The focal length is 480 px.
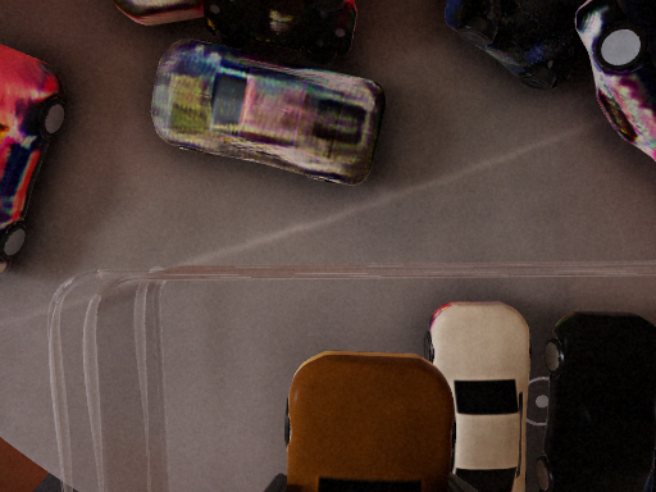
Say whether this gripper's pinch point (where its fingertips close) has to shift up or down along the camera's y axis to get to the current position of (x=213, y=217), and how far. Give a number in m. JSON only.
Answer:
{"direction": "up", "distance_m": 0.056}

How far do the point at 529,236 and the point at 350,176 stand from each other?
0.063 metres

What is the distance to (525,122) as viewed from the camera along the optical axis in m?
0.148

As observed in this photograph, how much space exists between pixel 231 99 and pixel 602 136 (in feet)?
0.371

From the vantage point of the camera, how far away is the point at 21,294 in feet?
0.504

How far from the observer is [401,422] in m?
0.092

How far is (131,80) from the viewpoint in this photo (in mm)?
145

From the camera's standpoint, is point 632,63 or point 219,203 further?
point 219,203

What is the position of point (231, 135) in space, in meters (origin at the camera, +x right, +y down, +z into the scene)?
(-0.026, -0.030, 0.129)

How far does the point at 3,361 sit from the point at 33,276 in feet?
0.102

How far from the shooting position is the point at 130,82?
0.477 feet

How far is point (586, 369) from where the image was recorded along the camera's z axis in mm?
142

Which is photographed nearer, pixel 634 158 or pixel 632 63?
pixel 632 63

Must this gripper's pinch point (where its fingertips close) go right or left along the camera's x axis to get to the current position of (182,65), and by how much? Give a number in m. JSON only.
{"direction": "left", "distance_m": 0.047}

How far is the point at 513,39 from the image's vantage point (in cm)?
13.0

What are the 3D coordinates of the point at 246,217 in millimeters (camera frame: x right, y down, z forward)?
(-26, -9, 151)

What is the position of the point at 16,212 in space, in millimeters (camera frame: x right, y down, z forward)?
(-91, -10, 141)

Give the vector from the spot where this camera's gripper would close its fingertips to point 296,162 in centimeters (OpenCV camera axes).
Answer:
(-1.6, -7.1, 3.1)

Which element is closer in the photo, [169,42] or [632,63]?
[632,63]

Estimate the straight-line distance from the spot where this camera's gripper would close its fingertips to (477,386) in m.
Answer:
0.052

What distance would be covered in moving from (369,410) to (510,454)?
7.1 centimetres

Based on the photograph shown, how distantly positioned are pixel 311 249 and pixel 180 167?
0.158 feet

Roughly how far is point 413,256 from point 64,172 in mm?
112

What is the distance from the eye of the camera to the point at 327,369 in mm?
94

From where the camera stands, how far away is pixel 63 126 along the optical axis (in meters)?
0.147
